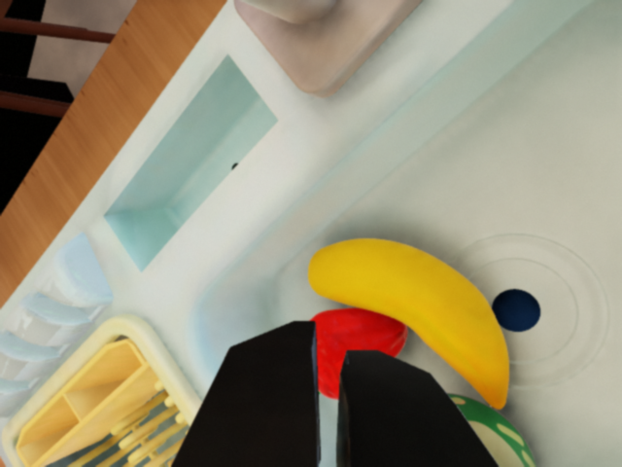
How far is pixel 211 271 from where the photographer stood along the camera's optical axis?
20.9 cm

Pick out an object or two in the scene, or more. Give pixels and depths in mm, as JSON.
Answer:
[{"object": "yellow banana toy", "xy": [470, 336], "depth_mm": 197}, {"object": "yellow dish rack", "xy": [114, 377], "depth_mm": 268}, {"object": "stool", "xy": [35, 28], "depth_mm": 1019}]

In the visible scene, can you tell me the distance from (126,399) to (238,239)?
4.24 inches

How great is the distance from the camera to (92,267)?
23.4 cm

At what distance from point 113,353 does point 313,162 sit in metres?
0.131

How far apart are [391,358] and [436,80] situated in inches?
4.38

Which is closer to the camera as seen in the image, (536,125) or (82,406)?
(536,125)

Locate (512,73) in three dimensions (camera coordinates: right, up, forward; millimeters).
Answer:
(76, 61, 202)

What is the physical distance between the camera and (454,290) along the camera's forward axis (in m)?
0.203

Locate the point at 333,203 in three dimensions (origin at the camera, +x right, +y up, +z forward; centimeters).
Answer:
(0.9, 1.2, 21.9)

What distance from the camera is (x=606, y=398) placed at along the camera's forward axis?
0.204 m

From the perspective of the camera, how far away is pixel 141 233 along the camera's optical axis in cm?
24.1

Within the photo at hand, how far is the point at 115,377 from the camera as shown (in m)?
0.268

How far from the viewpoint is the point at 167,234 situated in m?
0.252

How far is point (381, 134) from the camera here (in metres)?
0.178

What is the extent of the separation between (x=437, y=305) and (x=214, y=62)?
0.399ft

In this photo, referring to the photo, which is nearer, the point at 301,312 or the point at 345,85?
the point at 345,85

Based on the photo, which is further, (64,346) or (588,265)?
(64,346)
